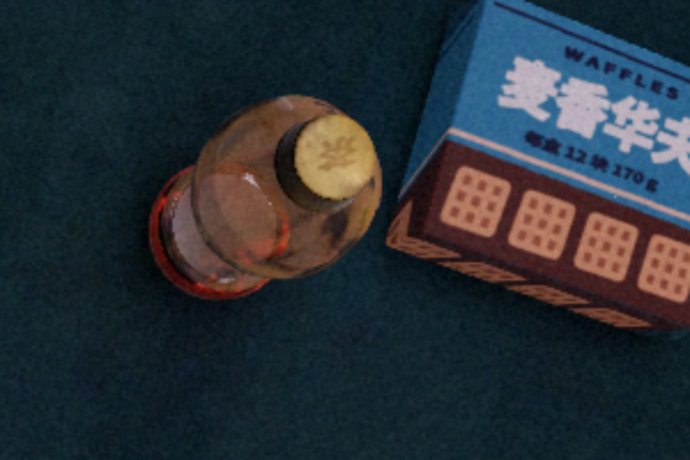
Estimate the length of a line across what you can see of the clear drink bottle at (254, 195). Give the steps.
Real span ≈ 6.9 cm
Endpoints: (204, 145), (326, 266)
Span in the image = √((326 - 204)² + (266 - 145)²) = 172 px
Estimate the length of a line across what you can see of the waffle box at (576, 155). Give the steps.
Real span ≈ 13.9 cm
Endpoints: (528, 294), (618, 39)
Span in the image = √((618 - 528)² + (294 - 39)²) = 270 px
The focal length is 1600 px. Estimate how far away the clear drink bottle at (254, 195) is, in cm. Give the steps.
Depth = focal length × real span / span in the image = 1600 × 6.9 / 172 = 64.2 cm
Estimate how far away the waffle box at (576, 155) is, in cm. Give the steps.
Depth = focal length × real span / span in the image = 1600 × 13.9 / 270 = 82.4 cm
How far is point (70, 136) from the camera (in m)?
0.76
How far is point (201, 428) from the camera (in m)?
0.77
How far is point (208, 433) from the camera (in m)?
0.77
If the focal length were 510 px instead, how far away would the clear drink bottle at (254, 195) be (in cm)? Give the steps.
Depth = focal length × real span / span in the image = 510 × 6.9 / 172 = 20.5 cm
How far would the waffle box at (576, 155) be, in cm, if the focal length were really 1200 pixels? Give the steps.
Depth = focal length × real span / span in the image = 1200 × 13.9 / 270 = 61.8 cm
